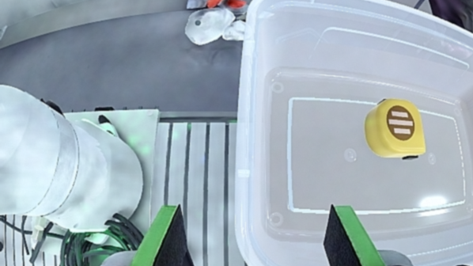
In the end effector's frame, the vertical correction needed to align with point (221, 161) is 7.6 cm down.
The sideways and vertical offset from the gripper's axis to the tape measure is 14.2 cm right and 1.4 cm up.
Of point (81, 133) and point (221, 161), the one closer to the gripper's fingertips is point (81, 133).
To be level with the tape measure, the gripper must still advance 11.9 cm.
